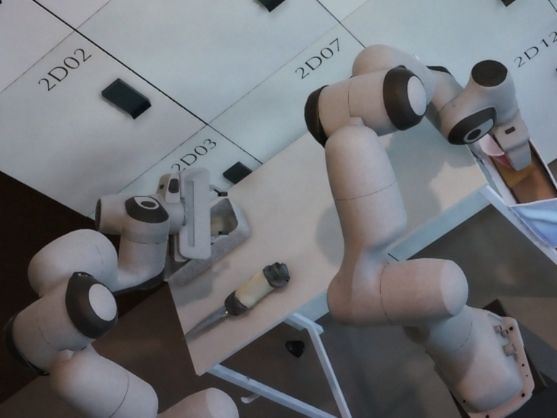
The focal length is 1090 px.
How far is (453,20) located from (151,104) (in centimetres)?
71.3

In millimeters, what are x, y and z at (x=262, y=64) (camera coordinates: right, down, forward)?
(-34, -318, 2394)

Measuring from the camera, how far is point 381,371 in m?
3.125

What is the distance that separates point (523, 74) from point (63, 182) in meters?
1.157

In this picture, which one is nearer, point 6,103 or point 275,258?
point 6,103

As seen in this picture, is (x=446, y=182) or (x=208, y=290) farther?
(x=208, y=290)

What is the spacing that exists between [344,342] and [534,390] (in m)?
1.245

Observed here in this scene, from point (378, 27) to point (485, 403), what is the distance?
0.876 meters

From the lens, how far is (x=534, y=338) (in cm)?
229.4

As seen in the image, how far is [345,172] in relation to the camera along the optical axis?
5.854 feet

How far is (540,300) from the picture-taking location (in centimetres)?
293.2

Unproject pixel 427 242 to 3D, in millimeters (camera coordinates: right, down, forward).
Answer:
(432, 98, 3157)

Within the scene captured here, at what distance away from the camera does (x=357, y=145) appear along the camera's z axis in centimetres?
177.7

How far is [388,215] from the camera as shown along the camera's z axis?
1.798 metres

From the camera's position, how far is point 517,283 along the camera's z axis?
2.989m

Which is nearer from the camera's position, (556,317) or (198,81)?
(198,81)

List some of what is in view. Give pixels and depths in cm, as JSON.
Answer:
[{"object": "locker door", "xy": [69, 120], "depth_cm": 233.8}]

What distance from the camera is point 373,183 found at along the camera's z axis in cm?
178.3
